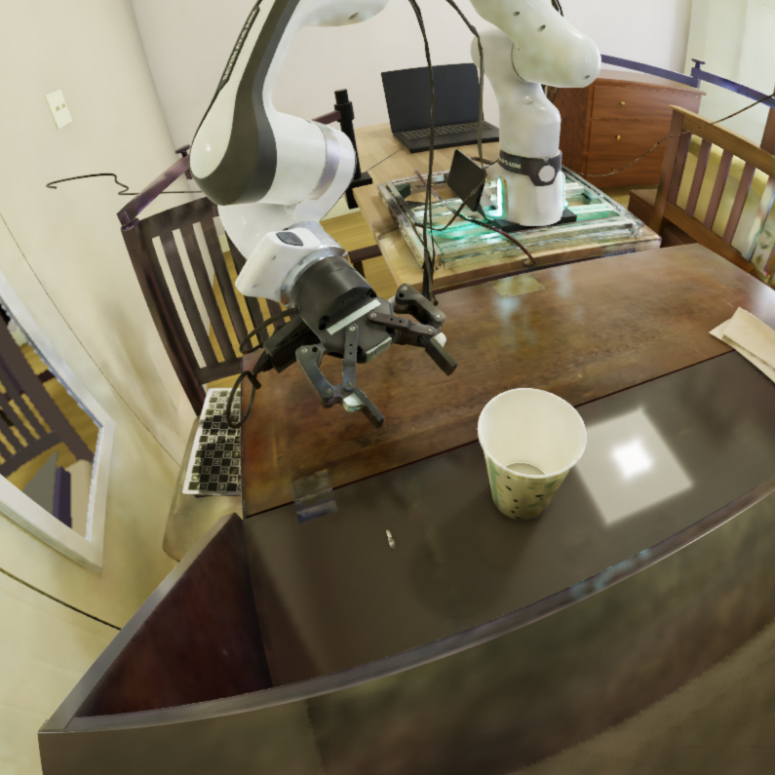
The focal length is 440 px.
open gripper how much for the white patterned coffee cup? [centimetres] No need to be exact. 8
Please compare the white patterned coffee cup and the chair @ (156, 291) and say which is nearer to the camera. white patterned coffee cup
